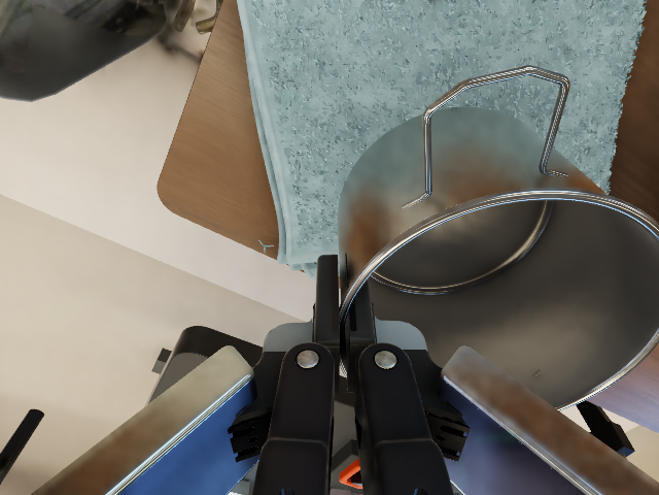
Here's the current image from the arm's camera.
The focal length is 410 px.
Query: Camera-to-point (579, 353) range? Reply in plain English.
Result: Roughly 13.9 centimetres.
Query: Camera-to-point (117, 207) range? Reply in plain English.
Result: Roughly 105.8 centimetres.
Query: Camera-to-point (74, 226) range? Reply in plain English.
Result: Roughly 109.8 centimetres.
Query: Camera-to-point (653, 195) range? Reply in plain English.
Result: Roughly 23.5 centimetres.
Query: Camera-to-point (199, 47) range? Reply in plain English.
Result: Roughly 82.8 centimetres.
